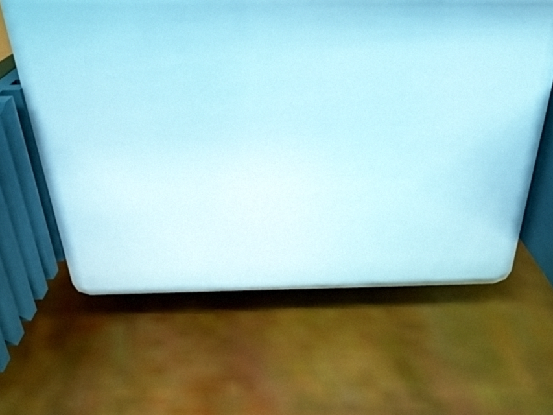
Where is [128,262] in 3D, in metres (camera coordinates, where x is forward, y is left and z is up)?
(0.077, 0.020, -0.007)

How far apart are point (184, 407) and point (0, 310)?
0.03 meters

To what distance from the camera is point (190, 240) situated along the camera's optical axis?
7.5 centimetres

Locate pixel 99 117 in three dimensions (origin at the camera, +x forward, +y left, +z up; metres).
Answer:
(0.067, 0.021, 0.011)

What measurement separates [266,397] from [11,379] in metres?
0.04

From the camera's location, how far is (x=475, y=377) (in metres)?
0.08

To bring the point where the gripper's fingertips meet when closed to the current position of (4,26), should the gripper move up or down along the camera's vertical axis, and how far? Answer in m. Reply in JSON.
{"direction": "up", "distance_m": 0.024}

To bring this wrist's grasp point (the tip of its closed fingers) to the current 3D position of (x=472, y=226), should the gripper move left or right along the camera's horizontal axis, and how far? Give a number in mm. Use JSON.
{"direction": "right", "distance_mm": 24}

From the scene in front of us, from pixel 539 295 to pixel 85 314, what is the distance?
2.90 inches

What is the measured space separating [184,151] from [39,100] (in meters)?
0.02

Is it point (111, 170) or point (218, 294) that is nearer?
point (111, 170)

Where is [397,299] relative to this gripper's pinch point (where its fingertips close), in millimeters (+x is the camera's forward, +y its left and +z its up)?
(9, -18, -27)

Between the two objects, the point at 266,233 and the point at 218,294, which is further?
the point at 218,294

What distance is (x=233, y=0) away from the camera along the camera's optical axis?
0.06 metres

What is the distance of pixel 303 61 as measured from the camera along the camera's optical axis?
64 millimetres

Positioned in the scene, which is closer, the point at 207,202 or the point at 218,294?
the point at 207,202

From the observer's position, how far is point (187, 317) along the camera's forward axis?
92 mm

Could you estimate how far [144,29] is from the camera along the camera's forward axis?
62 millimetres

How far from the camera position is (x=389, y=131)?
68 millimetres

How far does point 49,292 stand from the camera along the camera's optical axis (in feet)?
0.32

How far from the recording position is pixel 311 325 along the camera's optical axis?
0.09 meters

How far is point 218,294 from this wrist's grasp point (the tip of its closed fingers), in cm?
3.1

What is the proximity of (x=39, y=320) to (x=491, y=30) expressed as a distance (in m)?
0.08

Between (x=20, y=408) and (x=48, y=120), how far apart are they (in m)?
0.04

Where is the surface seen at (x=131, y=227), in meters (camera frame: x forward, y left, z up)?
(0.074, 0.019, -0.003)
